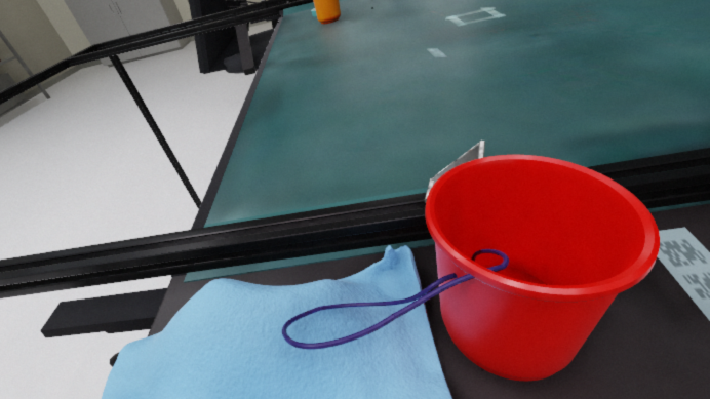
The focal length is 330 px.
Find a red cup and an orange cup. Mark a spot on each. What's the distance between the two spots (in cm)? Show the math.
Red cup: pixel (592, 230), depth ≈ 11.7 cm
Orange cup: pixel (323, 6), depth ≈ 64.8 cm
Offset across the image ≈ 36.5 cm
Depth offset = 64.8 − 11.7 = 53.1 cm
Straight-line distance = √(offset across the image² + depth offset²) = √(36.5² + 53.1²) = 64.4 cm
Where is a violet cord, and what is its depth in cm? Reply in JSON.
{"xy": [421, 298], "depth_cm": 9.7}
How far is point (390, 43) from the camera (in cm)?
48.5
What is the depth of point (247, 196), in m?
0.263
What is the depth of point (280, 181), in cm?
26.9
